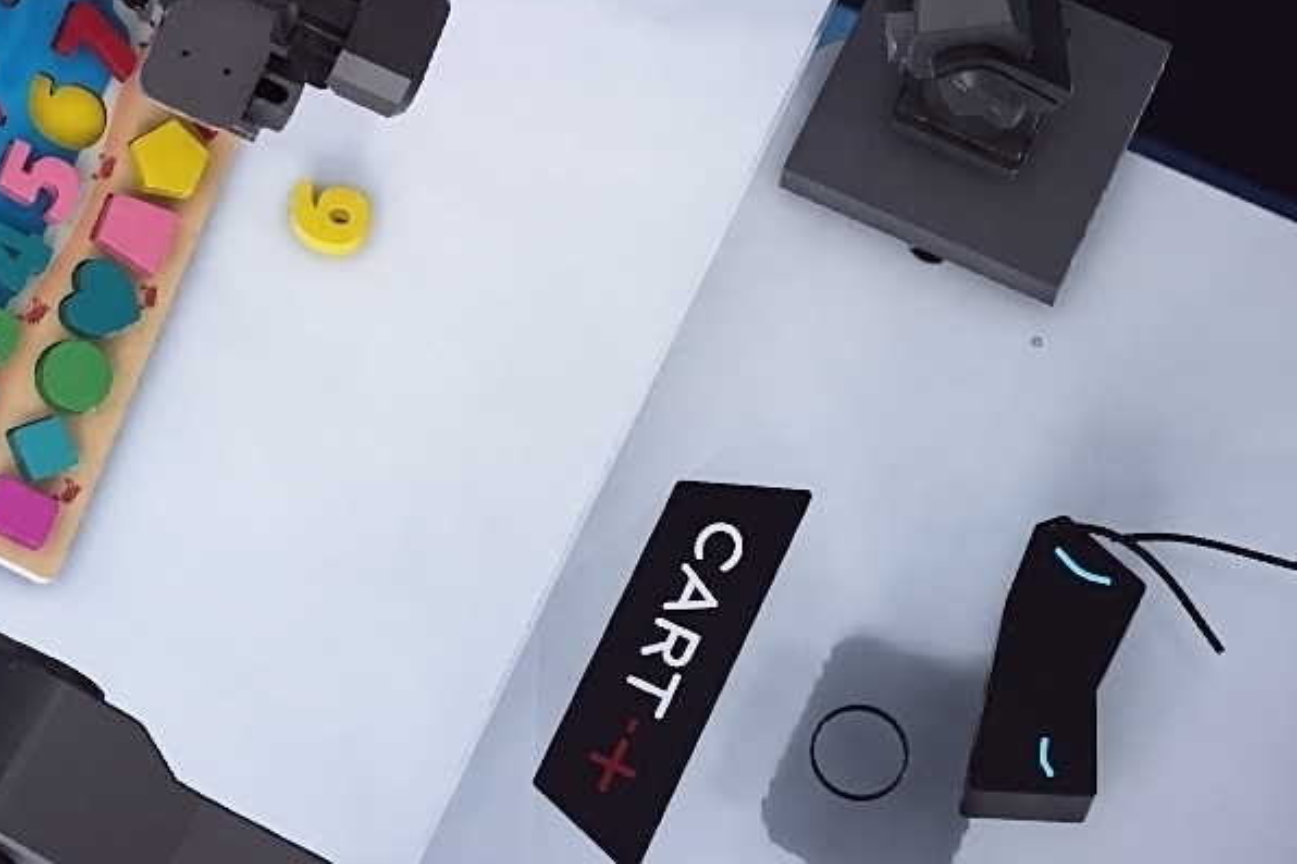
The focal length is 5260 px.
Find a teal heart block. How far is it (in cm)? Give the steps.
Location: (116, 301)
Edge pixels: (63, 324), (128, 280)
Size in pixels = sqrt((128 - 63)^2 + (324 - 280)^2) = 78 px
Real size ≈ 3.6 cm
Distance from the camera = focal length * real size / size in pixels = 5260 * 3.6 / 78 = 242.8 cm
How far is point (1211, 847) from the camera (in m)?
2.346
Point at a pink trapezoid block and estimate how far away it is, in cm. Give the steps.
Location: (118, 233)
Edge pixels: (100, 219), (168, 248)
Size in pixels = sqrt((168 - 100)^2 + (248 - 219)^2) = 74 px
Real size ≈ 3.4 cm
Distance from the camera = focal length * real size / size in pixels = 5260 * 3.4 / 74 = 241.7 cm
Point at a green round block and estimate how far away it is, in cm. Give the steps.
Location: (75, 375)
Edge pixels: (46, 404), (101, 350)
Size in pixels = sqrt((101 - 46)^2 + (404 - 350)^2) = 77 px
Real size ≈ 3.5 cm
Distance from the camera = focal length * real size / size in pixels = 5260 * 3.5 / 77 = 239.1 cm
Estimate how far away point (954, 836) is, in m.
2.346
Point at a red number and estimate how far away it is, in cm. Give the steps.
Location: (90, 33)
Edge pixels: (63, 24), (137, 56)
Size in pixels = sqrt((137 - 63)^2 + (56 - 24)^2) = 81 px
Real size ≈ 3.7 cm
Distance from the camera = focal length * real size / size in pixels = 5260 * 3.7 / 81 = 240.3 cm
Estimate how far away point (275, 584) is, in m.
2.343
